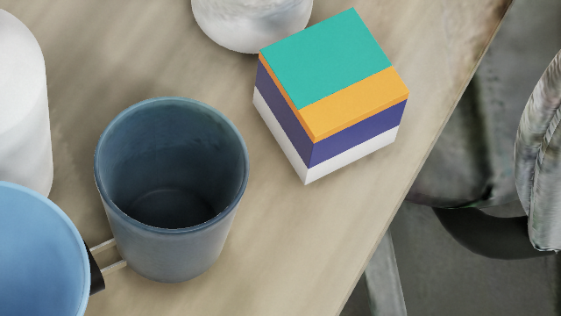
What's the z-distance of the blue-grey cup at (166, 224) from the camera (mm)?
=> 825 mm
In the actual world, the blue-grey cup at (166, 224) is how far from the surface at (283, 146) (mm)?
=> 76 mm
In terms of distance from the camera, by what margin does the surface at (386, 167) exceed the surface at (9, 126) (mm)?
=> 134 mm
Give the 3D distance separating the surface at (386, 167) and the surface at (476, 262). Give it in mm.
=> 790 mm
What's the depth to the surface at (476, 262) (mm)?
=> 1624 mm
